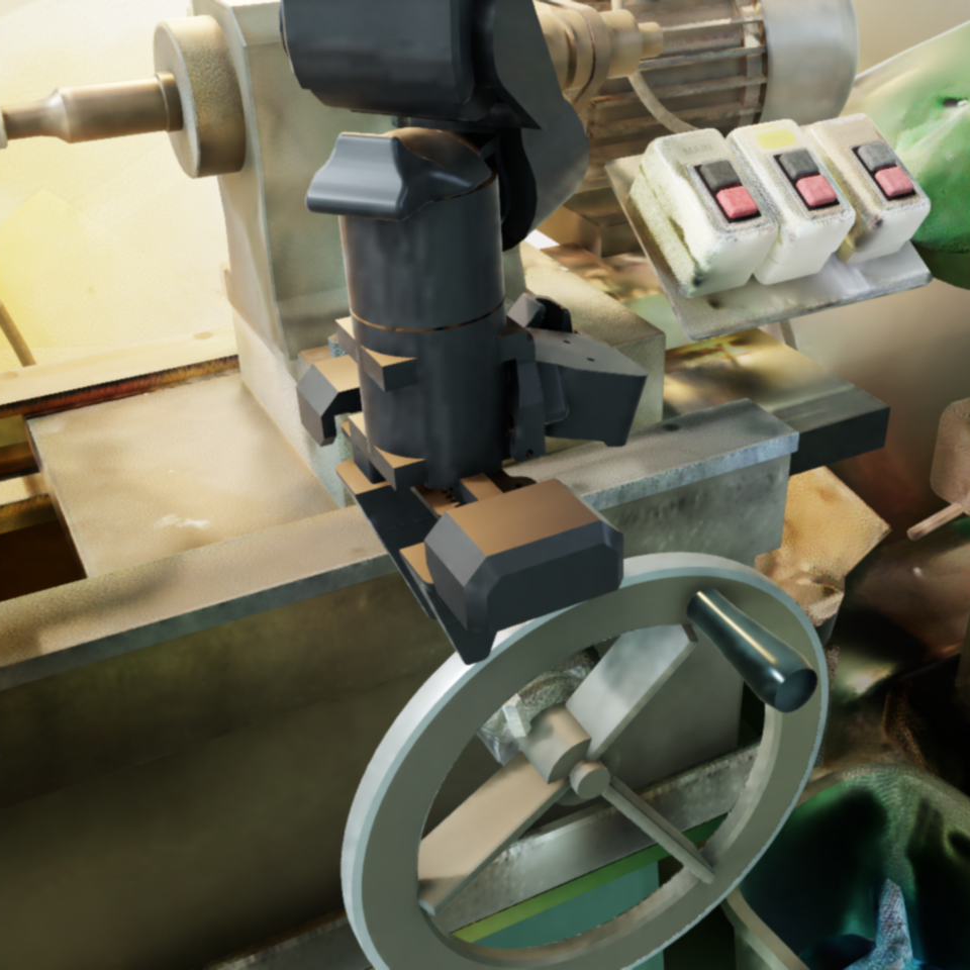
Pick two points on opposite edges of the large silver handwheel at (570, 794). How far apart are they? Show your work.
Real size ≈ 27.4 cm
Endpoints: (348, 918), (824, 655)
Size in the image = √((824 - 348)² + (918 - 655)²) = 544 px
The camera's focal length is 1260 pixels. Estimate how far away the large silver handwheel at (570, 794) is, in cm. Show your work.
Distance = focal length × real size / size in the image = 1260 × 27.4 / 544 = 63.5 cm
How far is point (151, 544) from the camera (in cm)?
64.3
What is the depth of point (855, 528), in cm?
138.9
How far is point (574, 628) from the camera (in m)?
0.56
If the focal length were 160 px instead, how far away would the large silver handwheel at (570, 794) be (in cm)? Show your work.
Distance = focal length × real size / size in the image = 160 × 27.4 / 544 = 8.1 cm
